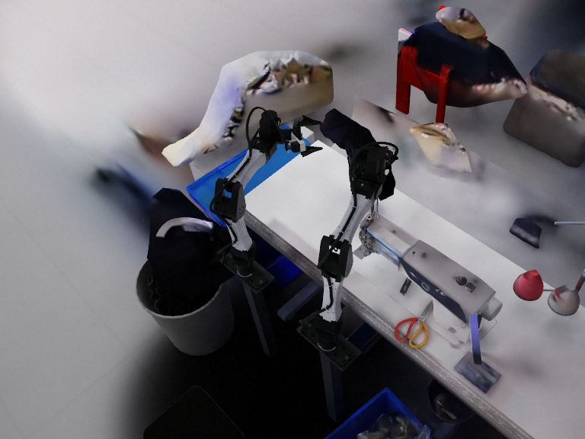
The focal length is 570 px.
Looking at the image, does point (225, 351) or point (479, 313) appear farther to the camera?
point (225, 351)

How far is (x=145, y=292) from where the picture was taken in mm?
2658

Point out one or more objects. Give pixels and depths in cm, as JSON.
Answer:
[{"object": "white tub", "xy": [195, 341], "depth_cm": 266.7}, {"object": "grey sack", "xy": [559, 113], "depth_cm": 319.4}, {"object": "sewing machine", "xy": [460, 299], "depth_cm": 178.2}]

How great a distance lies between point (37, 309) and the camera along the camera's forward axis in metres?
3.084

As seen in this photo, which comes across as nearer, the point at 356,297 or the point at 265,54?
the point at 356,297

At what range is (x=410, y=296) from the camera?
206.6cm

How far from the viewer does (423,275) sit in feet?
6.121

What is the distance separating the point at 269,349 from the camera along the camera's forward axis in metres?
2.686

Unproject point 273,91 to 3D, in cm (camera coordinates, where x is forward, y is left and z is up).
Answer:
(330.2, 10.9, 74.2)

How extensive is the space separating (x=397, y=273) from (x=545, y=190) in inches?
61.48

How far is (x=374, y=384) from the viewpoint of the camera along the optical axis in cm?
263.6

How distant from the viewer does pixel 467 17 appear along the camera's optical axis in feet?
9.825

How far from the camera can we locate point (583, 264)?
2245mm

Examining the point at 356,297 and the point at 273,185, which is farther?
the point at 273,185

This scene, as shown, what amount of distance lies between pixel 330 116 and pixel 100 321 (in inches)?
67.79

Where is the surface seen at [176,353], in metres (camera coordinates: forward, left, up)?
(2.835, 0.582, -0.670)

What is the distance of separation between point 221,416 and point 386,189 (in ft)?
3.502

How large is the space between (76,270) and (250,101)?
1.380 meters
